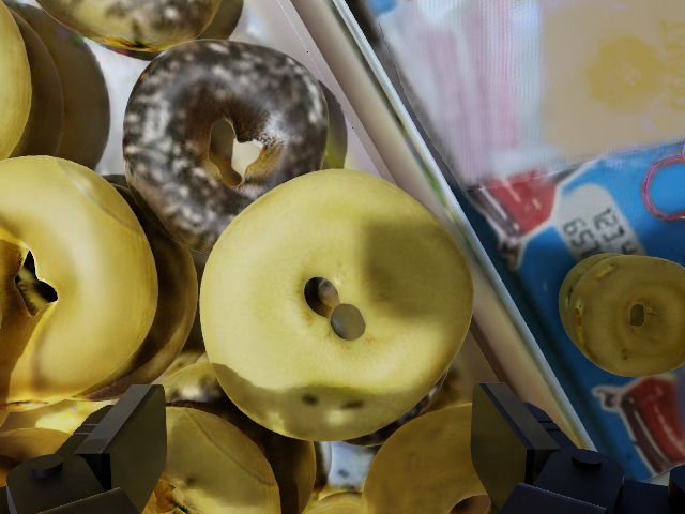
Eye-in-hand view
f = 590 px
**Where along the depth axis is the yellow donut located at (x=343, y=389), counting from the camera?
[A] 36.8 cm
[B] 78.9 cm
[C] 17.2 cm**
C

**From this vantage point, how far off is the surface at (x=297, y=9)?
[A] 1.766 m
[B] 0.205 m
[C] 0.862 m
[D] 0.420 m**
B

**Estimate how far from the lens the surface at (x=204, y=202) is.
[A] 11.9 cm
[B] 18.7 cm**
B

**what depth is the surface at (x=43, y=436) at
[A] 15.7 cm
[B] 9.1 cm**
A

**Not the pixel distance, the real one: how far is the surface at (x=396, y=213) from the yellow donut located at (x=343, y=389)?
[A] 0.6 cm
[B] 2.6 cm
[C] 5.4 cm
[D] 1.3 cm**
C

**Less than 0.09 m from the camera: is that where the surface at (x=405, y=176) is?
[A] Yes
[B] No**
B

